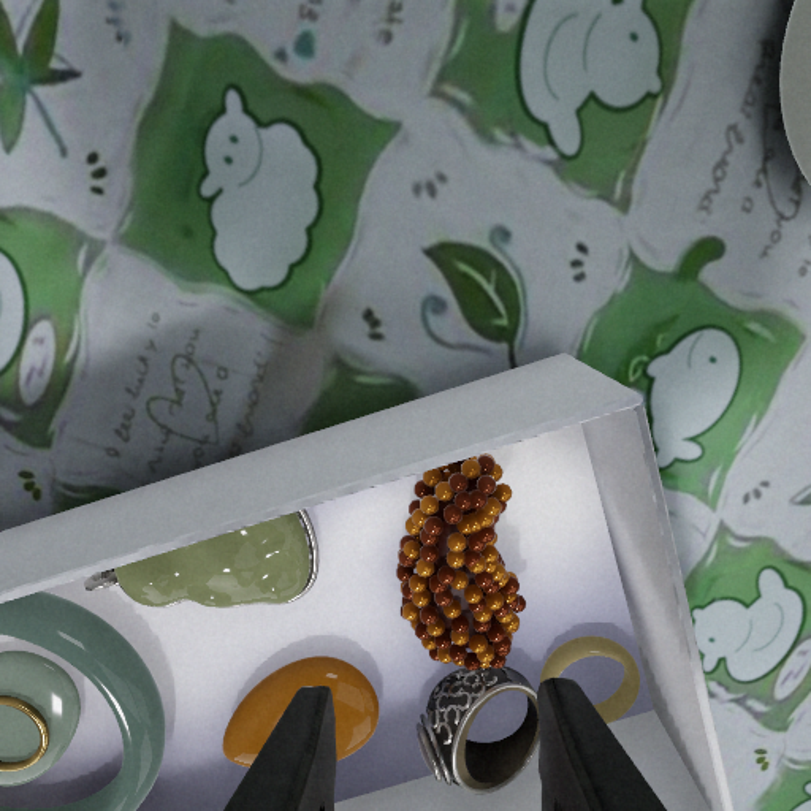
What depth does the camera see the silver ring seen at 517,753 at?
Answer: It's about 15.2 centimeters away.
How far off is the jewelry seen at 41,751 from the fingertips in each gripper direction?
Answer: The move is 8.7 centimeters left, 5.1 centimeters down and 2.7 centimeters forward.
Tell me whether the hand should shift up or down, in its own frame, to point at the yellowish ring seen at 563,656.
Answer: To aim directly at the yellowish ring seen at 563,656, the end effector must shift, in its own frame, down.
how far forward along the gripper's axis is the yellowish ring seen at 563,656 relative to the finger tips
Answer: About 3.8 centimeters.
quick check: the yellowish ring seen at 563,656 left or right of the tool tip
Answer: I'm going with right.
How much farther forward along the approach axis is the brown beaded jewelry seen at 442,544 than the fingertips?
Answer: About 3.9 centimeters, forward only.
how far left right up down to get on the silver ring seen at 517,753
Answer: About 2.2 centimeters right and 5.6 centimeters down.
